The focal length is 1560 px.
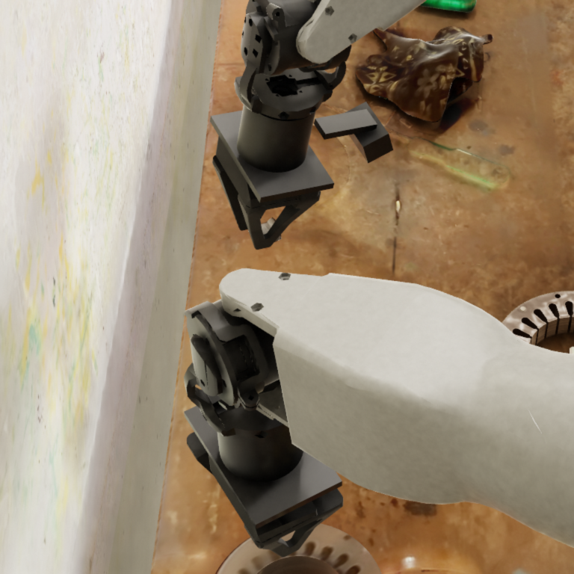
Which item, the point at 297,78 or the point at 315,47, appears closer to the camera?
the point at 315,47

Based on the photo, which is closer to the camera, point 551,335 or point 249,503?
point 249,503

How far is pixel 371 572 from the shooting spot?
1.135 metres

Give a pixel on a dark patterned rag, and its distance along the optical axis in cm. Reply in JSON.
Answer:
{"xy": [448, 66], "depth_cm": 149.7}

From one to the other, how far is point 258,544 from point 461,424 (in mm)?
250

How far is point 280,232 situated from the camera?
1.317 metres

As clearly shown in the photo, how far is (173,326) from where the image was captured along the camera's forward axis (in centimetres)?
178.7

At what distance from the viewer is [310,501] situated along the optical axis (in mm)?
1025

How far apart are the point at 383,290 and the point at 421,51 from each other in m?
0.672

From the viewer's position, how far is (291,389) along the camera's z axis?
0.898m

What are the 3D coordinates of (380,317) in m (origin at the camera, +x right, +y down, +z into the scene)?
(0.053, 0.017, 0.884)

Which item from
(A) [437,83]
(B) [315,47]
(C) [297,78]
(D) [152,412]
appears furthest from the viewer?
(D) [152,412]

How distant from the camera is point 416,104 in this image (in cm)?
150.2

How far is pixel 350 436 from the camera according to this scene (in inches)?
34.70

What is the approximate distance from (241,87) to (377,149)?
157 millimetres

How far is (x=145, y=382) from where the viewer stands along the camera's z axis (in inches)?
63.21

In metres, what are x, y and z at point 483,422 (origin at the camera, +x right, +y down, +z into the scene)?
(0.104, 0.072, 0.828)

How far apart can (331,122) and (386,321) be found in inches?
16.78
